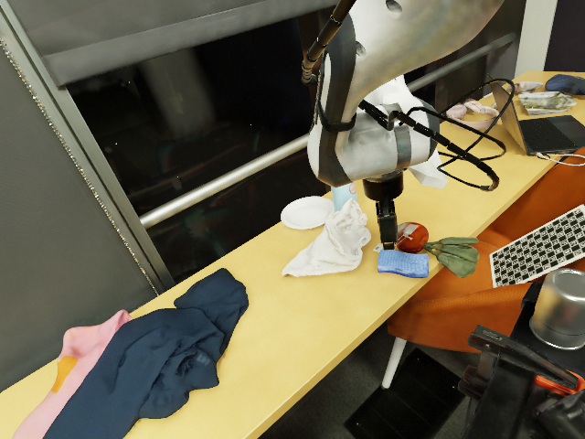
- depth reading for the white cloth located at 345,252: 795 mm
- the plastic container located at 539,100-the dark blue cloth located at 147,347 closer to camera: The dark blue cloth
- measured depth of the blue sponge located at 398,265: 767 mm
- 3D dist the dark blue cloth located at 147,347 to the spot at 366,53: 643 mm
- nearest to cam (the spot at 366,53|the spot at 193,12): The spot at 366,53
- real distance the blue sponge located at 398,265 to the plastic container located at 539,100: 1082 mm
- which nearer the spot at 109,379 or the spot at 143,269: The spot at 109,379
